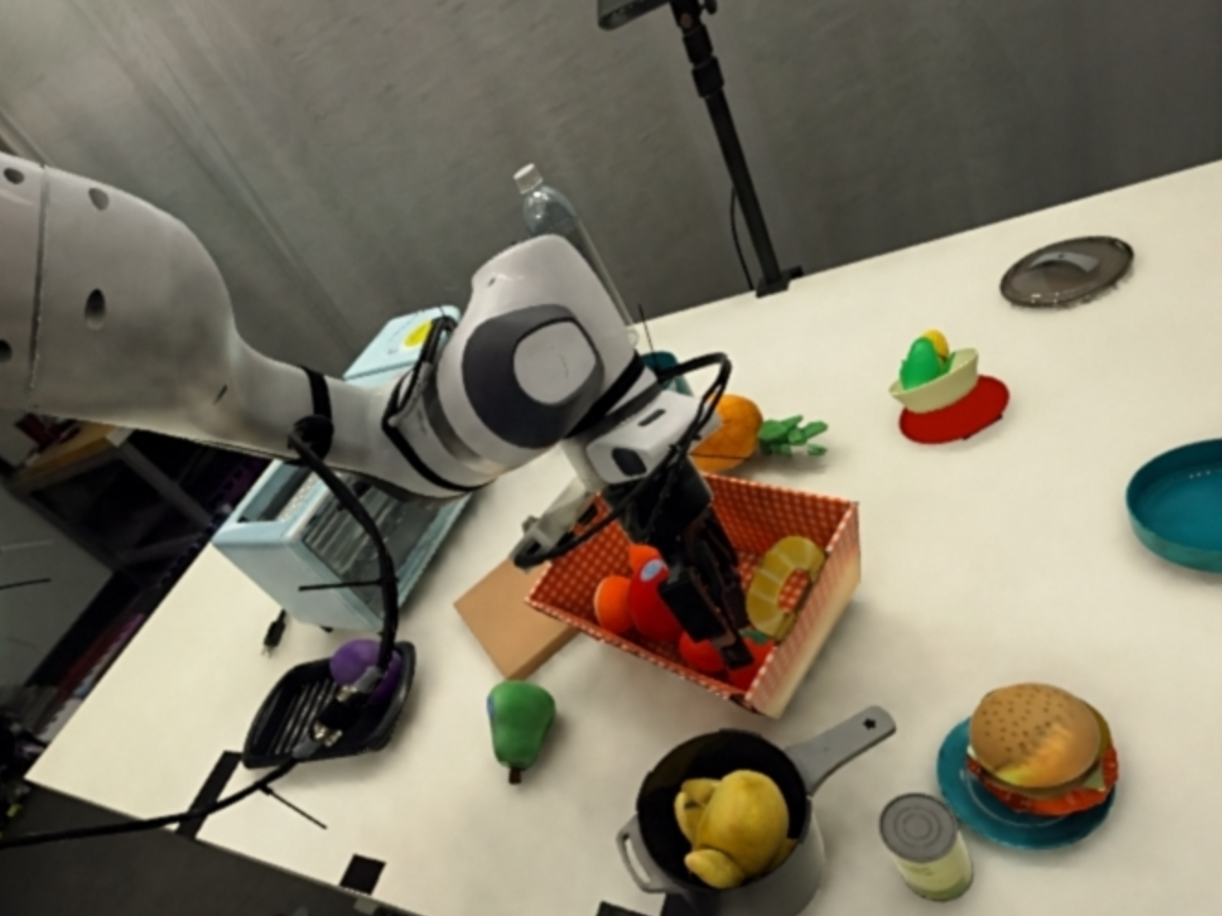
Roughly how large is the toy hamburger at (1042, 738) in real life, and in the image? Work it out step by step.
True size ≈ 8.0 cm
Endpoints: (1042, 683), (1042, 814)
Size in the image = 814 - 683 = 131 px
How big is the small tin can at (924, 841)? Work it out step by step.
True size ≈ 7.4 cm
Endpoints: (901, 794), (954, 899)
Size in the image = √((954 - 901)² + (899 - 794)²) = 118 px
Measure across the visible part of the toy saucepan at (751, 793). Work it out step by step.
True size ≈ 10.9 cm
Endpoints: (667, 752), (818, 826)
Size in the image = √((818 - 667)² + (826 - 752)²) = 168 px
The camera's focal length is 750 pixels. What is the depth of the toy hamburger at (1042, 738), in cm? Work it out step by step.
Depth = focal length × true size / size in the image = 750 × 8.0 / 131 = 45.8 cm
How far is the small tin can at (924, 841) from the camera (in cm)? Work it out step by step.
Depth = focal length × true size / size in the image = 750 × 7.4 / 118 = 47.0 cm
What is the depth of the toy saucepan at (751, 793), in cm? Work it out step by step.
Depth = focal length × true size / size in the image = 750 × 10.9 / 168 = 48.7 cm
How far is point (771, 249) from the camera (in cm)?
102.9
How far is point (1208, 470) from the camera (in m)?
0.565
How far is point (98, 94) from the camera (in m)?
1.689
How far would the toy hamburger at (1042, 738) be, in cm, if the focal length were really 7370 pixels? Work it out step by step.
Depth = focal length × true size / size in the image = 7370 × 8.0 / 131 = 450.1 cm
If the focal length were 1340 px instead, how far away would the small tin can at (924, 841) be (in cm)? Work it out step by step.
Depth = focal length × true size / size in the image = 1340 × 7.4 / 118 = 84.0 cm
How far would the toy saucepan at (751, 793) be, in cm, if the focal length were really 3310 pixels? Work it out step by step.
Depth = focal length × true size / size in the image = 3310 × 10.9 / 168 = 214.8 cm
